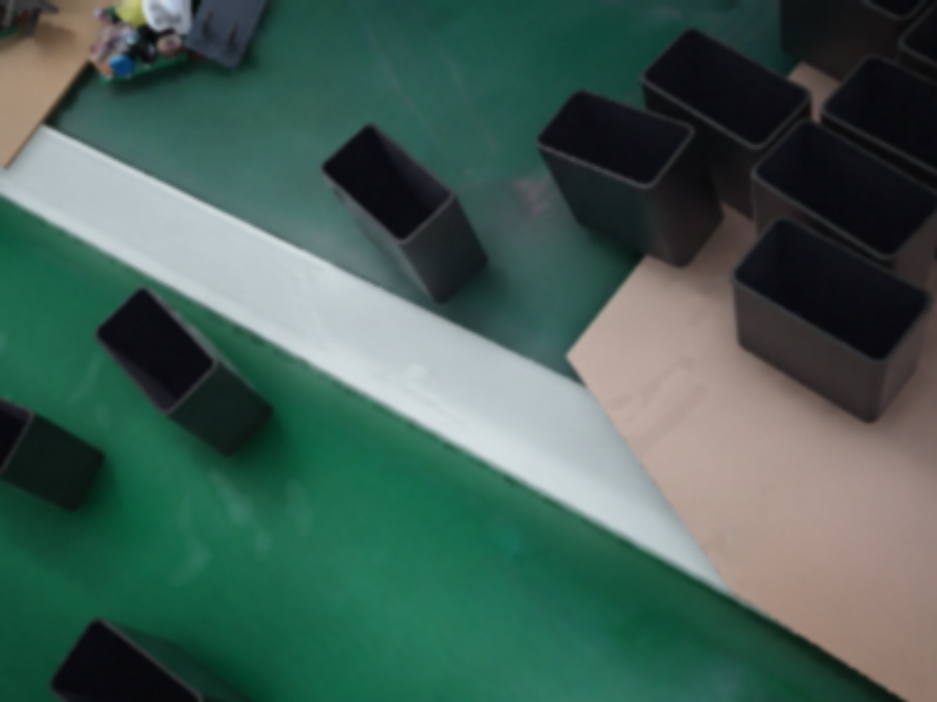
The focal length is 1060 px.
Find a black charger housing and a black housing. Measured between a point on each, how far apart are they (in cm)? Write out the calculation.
Black charger housing: at (385, 211), depth: about 45.0 cm
Black housing: at (842, 199), depth: about 37.0 cm
Offset in the image plane: about 16.4 cm
Depth offset = 45.0 - 37.0 = 8.0 cm
Distance = sqrt(offset in the image plane^2 + depth offset^2) = sqrt(16.4^2 + 8.0^2) = 18.2 cm
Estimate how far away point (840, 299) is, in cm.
35.5
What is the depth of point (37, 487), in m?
0.42
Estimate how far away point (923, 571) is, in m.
0.33
